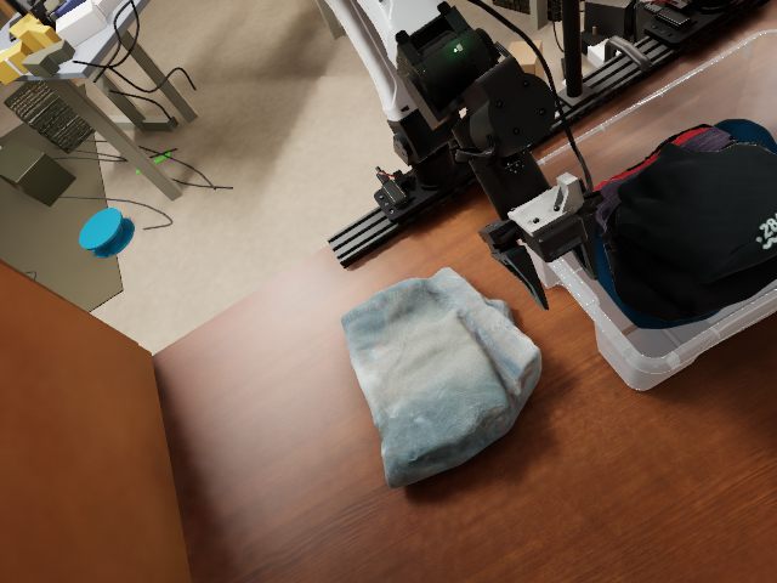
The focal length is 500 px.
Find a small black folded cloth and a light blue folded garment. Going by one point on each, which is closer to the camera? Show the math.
Small black folded cloth: pixel (718, 226), depth: about 52.6 cm
Light blue folded garment: pixel (413, 349), depth: about 64.4 cm
Depths: 52.6 < 64.4
Closer to the camera: small black folded cloth
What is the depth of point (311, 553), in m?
0.595
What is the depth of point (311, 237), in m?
1.877
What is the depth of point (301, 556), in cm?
59.7
